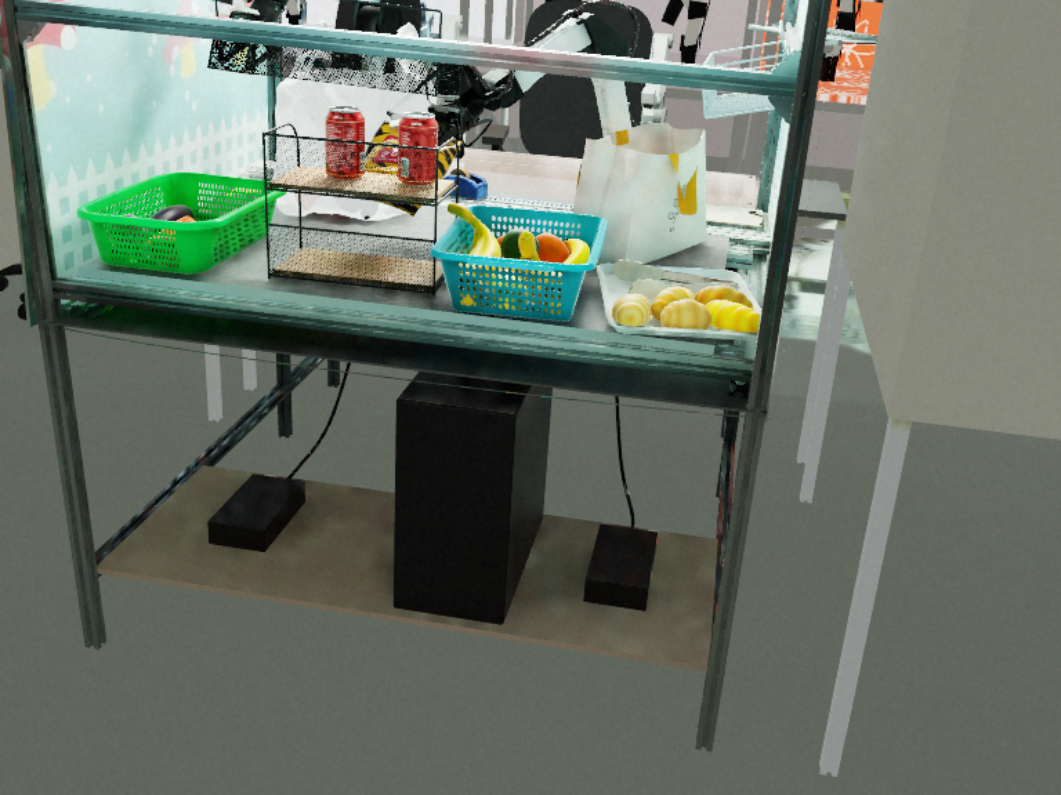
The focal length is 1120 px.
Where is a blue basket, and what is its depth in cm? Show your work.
Location: (571, 282)
Edges: (431, 254), (591, 269)
Size in pixels = √((591 - 431)² + (269 - 254)²) = 161 px
Actual size ≈ 25.2 cm
Distance = focal length · actual size / size in pixels = 1120 · 25.2 / 161 = 175.3 cm
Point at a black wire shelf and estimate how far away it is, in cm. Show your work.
Location: (343, 265)
Edges: (349, 285), (362, 142)
Size in pixels = √((362 - 349)² + (285 - 142)²) = 144 px
Actual size ≈ 24.5 cm
Distance = focal length · actual size / size in pixels = 1120 · 24.5 / 144 = 190.6 cm
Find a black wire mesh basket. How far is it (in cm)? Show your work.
Location: (441, 76)
Edges: (208, 56), (461, 82)
Size in pixels = √((461 - 208)² + (82 - 56)²) = 254 px
Actual size ≈ 39.2 cm
Distance = focal length · actual size / size in pixels = 1120 · 39.2 / 254 = 172.9 cm
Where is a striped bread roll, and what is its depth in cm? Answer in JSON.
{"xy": [634, 309], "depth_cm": 174.2}
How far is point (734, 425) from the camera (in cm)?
284.6
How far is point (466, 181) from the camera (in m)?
2.539
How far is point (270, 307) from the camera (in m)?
1.848
